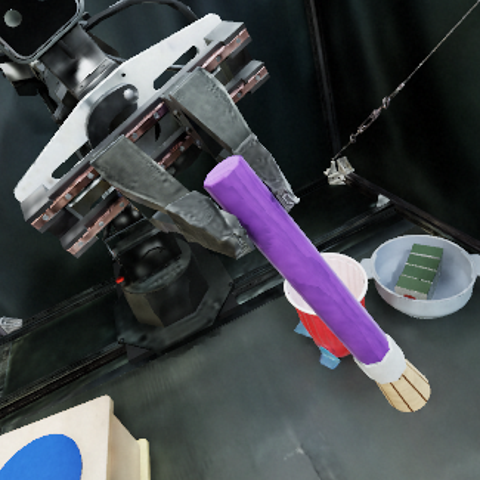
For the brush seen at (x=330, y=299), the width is 17 millimetres.
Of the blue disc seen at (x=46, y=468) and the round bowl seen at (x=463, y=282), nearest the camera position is the blue disc.
